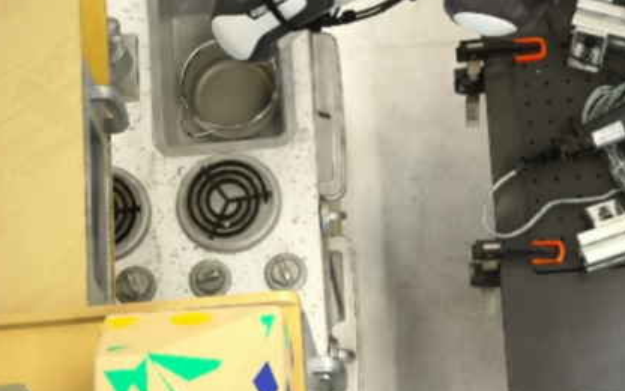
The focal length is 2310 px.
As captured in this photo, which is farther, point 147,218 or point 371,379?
point 371,379

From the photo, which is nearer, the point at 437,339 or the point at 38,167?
the point at 38,167

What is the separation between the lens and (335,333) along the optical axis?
3.016 meters

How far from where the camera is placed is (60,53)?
258.2 cm

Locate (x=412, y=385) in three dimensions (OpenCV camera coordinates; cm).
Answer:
(14.8, 28.2, 343.5)

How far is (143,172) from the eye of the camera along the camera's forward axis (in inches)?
117.30

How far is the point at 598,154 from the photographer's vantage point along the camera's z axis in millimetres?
2772

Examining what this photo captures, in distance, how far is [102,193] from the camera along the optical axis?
2.672m

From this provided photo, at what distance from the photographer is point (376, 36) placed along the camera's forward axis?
364.4 centimetres

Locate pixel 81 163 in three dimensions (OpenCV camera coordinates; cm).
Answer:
(-25.2, -3.5, 253.2)

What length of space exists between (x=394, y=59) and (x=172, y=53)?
0.614 meters

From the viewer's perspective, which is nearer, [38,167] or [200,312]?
[200,312]

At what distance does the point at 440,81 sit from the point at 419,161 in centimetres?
13.7

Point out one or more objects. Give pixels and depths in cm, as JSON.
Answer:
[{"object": "silver pot", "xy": [251, 101], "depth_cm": 307.2}]

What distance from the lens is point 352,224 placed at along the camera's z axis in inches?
139.15

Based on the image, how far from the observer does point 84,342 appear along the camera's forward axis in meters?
2.437

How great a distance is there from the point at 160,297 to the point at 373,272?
0.652 metres

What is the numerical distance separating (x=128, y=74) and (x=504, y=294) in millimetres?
605
